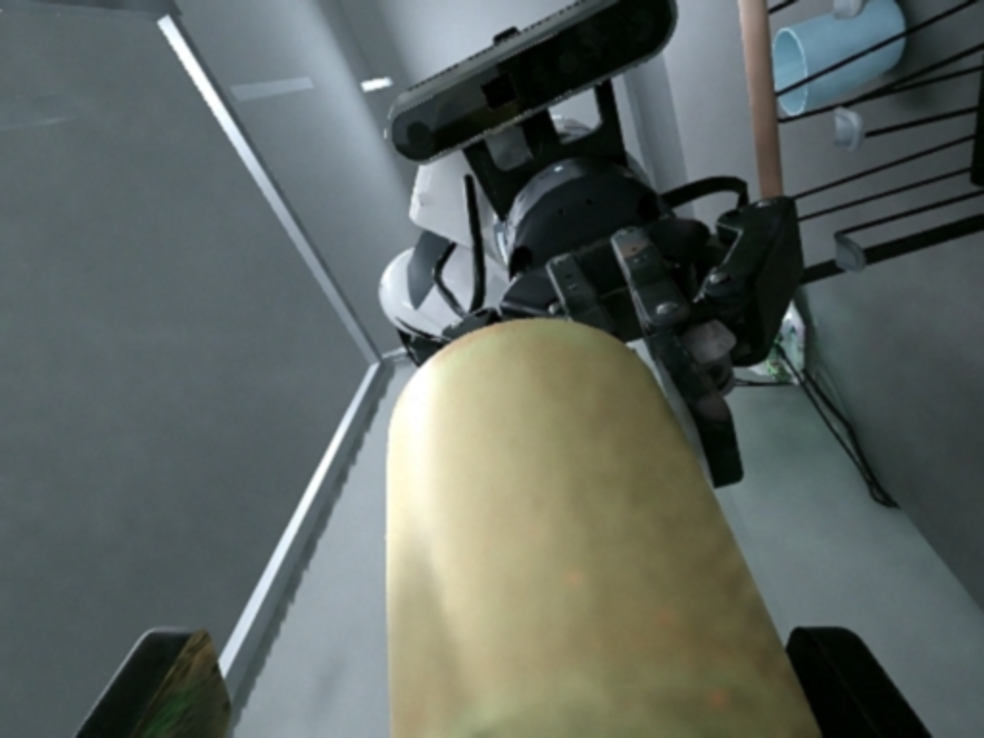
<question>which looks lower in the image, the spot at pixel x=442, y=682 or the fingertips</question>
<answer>The spot at pixel x=442, y=682</answer>
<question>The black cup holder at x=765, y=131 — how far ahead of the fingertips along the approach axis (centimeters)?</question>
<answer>28.0 centimeters</answer>
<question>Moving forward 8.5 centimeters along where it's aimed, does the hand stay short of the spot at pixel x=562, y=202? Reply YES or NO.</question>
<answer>YES</answer>
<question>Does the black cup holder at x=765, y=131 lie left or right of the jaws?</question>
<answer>Right</answer>
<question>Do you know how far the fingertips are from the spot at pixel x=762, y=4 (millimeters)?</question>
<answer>337 millimeters</answer>
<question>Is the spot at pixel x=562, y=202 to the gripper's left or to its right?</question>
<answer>Right</answer>
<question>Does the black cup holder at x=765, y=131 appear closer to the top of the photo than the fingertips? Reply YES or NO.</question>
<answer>YES</answer>
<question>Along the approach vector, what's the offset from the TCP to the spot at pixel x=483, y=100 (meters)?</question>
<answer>0.165 meters</answer>
